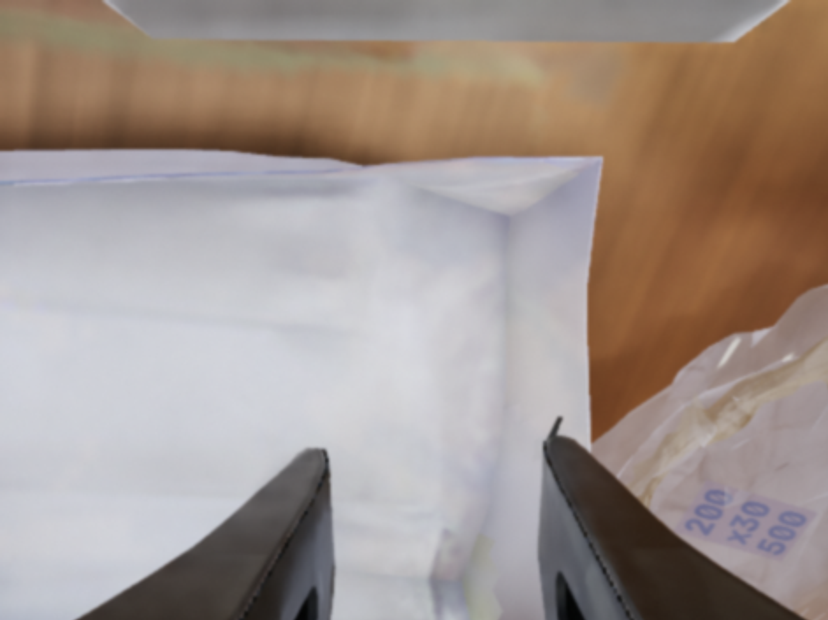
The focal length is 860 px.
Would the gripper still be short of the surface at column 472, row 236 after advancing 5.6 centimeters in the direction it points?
yes

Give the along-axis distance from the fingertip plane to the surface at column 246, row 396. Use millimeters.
85 millimeters

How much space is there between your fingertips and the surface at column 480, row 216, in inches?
3.5 inches

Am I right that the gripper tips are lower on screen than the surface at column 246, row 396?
yes

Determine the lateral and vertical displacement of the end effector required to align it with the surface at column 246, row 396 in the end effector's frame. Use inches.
left: 1.9 inches, down: 1.7 inches

